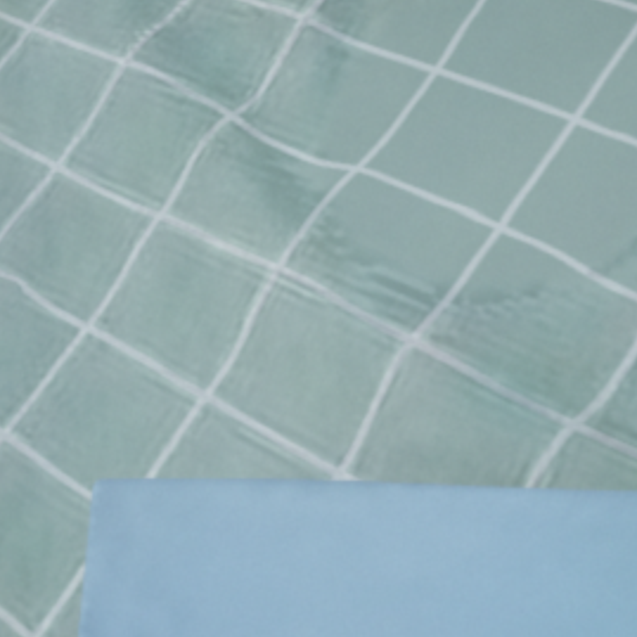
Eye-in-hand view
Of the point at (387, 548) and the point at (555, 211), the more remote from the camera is the point at (555, 211).
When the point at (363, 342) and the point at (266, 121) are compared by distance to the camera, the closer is the point at (363, 342).
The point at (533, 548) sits 13.8 centimeters from the camera.
